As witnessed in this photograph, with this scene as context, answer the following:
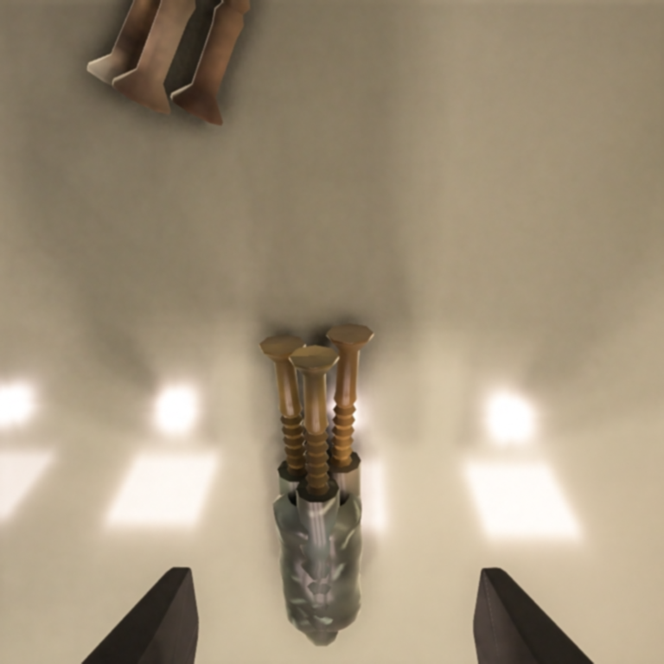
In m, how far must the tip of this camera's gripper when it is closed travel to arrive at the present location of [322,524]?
0.01

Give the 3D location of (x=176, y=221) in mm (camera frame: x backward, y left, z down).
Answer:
(-89, 25, -18)

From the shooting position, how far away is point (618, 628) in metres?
0.13

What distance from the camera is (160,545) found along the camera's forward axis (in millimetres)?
118

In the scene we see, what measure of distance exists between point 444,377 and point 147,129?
0.210 ft

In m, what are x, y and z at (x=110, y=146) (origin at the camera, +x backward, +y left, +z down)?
(-0.084, 0.034, -0.028)

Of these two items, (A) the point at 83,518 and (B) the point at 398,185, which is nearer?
(B) the point at 398,185

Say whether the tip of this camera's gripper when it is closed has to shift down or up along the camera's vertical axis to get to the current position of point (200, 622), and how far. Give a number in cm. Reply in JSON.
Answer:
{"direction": "down", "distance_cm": 2.6}

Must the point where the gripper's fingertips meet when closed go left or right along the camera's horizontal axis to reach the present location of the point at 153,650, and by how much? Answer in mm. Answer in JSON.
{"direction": "left", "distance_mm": 22}

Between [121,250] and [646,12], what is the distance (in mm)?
85

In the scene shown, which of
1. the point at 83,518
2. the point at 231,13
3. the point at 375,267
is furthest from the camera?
the point at 83,518

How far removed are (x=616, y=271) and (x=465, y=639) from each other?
9.1cm

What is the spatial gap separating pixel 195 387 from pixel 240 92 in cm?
5.1

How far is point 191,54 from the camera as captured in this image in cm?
7.9

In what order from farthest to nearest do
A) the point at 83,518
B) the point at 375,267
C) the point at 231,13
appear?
1. the point at 83,518
2. the point at 375,267
3. the point at 231,13

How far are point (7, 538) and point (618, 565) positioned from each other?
0.13 meters

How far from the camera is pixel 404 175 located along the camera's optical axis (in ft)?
0.28

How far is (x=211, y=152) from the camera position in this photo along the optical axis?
8.4cm

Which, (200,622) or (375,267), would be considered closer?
(375,267)

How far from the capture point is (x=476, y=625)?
0.286ft

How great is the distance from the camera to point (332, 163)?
0.278 ft

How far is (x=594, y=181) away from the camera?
0.09m

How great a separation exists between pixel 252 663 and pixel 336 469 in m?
0.07

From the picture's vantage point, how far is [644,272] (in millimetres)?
91

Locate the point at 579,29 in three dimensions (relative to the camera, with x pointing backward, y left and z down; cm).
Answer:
(-7.7, -3.4, -4.2)

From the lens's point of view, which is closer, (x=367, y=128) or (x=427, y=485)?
(x=367, y=128)

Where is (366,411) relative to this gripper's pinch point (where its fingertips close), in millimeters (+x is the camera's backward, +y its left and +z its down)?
(-16, -6, -27)
